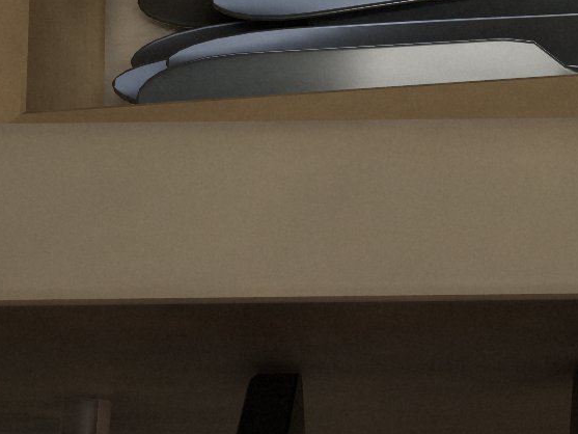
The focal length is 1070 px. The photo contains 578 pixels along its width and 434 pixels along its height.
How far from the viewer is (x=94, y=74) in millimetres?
260

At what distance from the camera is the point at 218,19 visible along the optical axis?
10.42 inches

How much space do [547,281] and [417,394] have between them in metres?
0.080

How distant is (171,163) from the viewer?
0.105 m

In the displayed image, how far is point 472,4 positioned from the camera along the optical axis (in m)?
0.244

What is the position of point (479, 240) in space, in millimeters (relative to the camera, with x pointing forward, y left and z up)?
(99, -18, -2)

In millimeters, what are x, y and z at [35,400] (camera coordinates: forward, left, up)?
(184, 41, -30)

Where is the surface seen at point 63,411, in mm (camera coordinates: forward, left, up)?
(180, 36, -32)

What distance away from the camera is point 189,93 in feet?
0.770

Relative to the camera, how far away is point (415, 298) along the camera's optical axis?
3.89 inches

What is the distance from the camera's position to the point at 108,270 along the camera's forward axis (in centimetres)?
10.2

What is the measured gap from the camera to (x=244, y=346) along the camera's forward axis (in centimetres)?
12.6

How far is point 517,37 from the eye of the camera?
23.3cm
